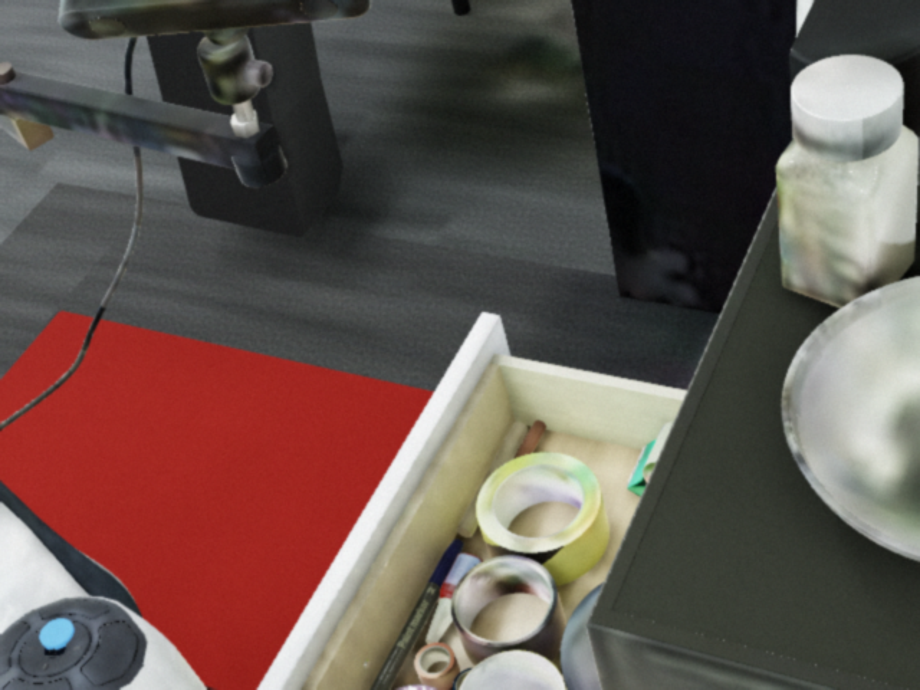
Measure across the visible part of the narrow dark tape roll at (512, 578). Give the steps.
Physical span ≈ 8.9 cm
Edge pixels: (451, 613), (561, 605)
Span in pixels = √((561 − 451)² + (613 − 605)²) = 110 px
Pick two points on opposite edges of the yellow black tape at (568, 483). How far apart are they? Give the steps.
Physical span ≈ 11.8 cm
Edge pixels: (523, 455), (565, 583)
Span in pixels = √((565 − 523)² + (583 − 455)²) = 135 px
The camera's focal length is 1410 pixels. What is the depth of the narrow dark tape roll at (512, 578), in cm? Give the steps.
Depth = focal length × physical span / span in pixels = 1410 × 8.9 / 110 = 114.1 cm
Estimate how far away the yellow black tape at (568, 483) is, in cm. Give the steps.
Depth = focal length × physical span / span in pixels = 1410 × 11.8 / 135 = 123.2 cm
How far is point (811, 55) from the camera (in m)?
0.592
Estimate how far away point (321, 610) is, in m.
1.096
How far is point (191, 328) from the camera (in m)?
2.634
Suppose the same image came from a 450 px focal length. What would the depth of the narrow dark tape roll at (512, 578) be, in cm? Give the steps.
Depth = focal length × physical span / span in pixels = 450 × 8.9 / 110 = 36.4 cm
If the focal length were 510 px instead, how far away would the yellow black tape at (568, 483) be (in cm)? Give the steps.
Depth = focal length × physical span / span in pixels = 510 × 11.8 / 135 = 44.6 cm
